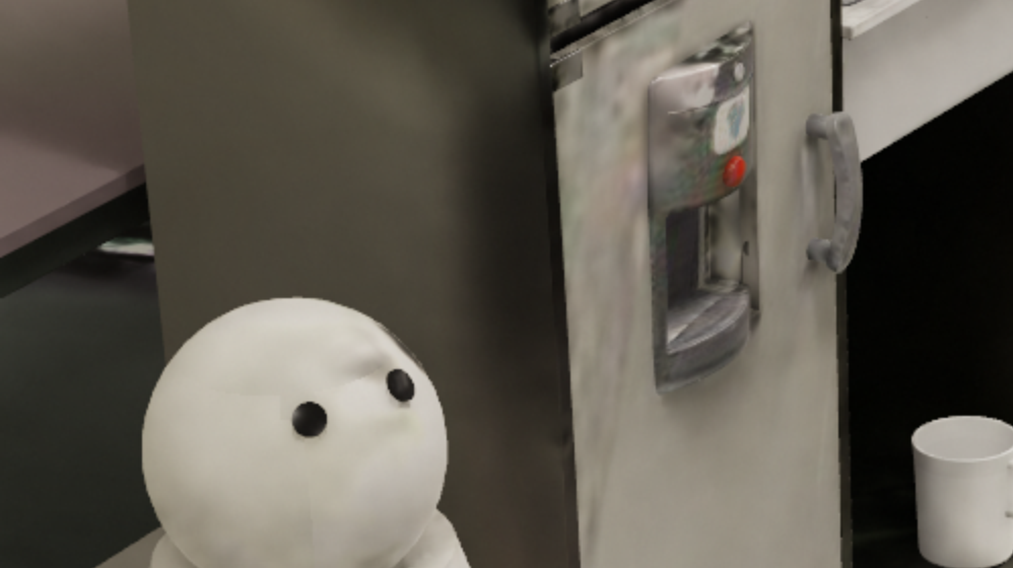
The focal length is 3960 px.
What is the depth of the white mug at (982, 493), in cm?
275.4
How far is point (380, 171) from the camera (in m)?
2.159
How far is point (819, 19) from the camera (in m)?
2.297
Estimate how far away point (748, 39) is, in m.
2.205
